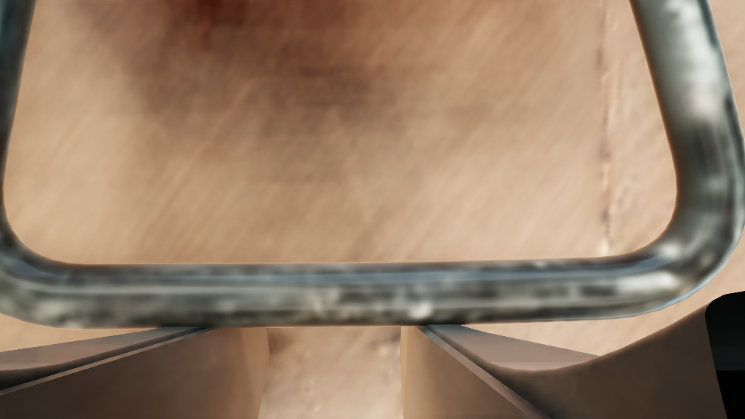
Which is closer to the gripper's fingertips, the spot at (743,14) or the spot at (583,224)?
The spot at (583,224)
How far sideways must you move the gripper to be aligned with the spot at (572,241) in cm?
Right: 4.7 cm
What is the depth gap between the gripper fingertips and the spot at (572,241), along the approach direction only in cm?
1.6 cm
